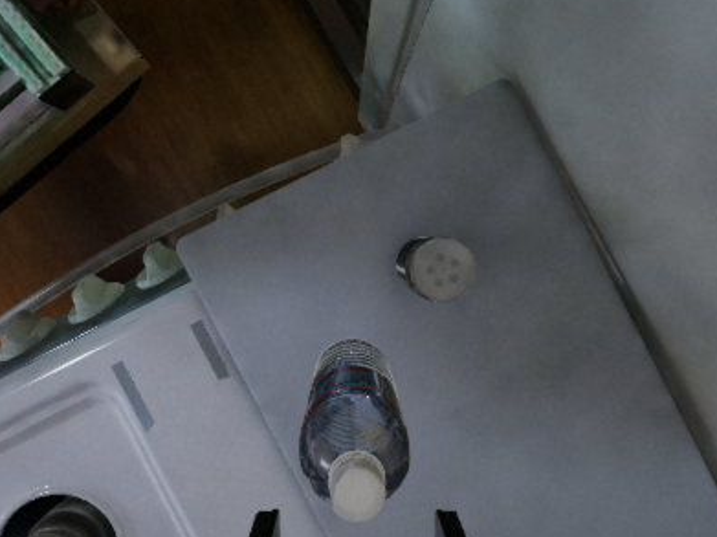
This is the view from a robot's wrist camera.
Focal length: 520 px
For this image, determine the depth of the clear plastic water bottle @ (340, 426). (Unit: mm) Answer in JSON.
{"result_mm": 239}
quick q: the spot at pixel (147, 255) under 640 mm from the cam? Answer in JSON.
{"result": true}
What's the 3D distance the spot at pixel (501, 283) to the spot at pixel (640, 455)? (Unit: mm) Answer in JSON.
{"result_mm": 174}
